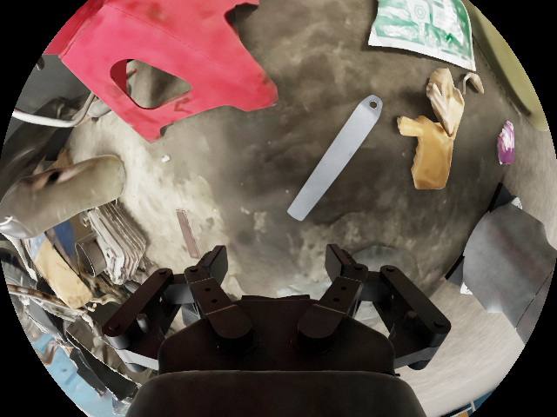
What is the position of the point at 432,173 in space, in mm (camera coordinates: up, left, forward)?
(38, -166, 162)

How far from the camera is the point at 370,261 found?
22.3 centimetres

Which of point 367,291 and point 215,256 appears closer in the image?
point 367,291

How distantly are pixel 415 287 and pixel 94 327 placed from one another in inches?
20.02

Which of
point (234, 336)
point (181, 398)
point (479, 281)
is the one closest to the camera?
point (181, 398)

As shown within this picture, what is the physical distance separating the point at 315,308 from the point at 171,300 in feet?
0.27

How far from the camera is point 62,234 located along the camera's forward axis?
21.5 centimetres

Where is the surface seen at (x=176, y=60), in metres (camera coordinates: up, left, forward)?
(0.112, 0.077, 0.103)

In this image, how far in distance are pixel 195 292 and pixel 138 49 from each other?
0.528 ft

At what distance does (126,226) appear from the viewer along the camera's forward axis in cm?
27.4

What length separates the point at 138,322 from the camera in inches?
2.15

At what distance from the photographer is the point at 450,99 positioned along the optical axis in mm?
129

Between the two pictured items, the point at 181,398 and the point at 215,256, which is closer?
the point at 181,398

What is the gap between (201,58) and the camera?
10.8 cm

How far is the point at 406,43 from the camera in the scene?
0.377ft

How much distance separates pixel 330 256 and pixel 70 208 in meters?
0.34

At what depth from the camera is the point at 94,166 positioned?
0.20 metres
